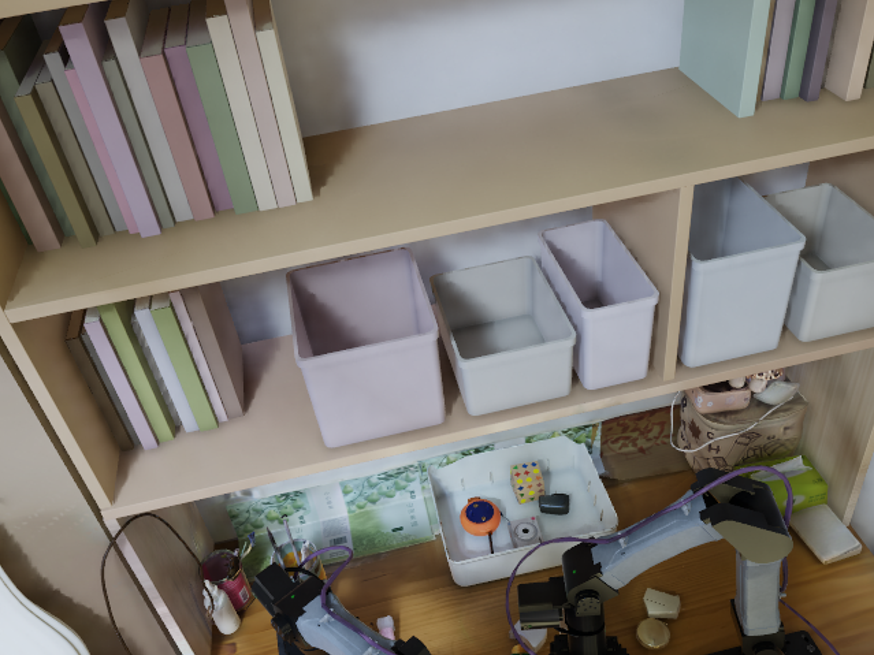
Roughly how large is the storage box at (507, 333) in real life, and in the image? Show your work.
Actual span ≈ 19.1 cm
Edge pixels: (446, 347), (568, 320)
Span in pixels = sqrt((568 - 446)^2 + (347 - 320)^2) = 125 px
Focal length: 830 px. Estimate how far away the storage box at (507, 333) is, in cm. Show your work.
Depth = focal length * actual span / span in pixels = 830 * 19.1 / 125 = 126.8 cm
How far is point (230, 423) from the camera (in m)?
1.238
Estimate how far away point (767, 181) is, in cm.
139.6
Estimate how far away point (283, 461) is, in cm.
116.4
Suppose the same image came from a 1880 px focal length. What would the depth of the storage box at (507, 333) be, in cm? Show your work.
Depth = focal length * actual span / span in pixels = 1880 * 19.1 / 125 = 287.3 cm
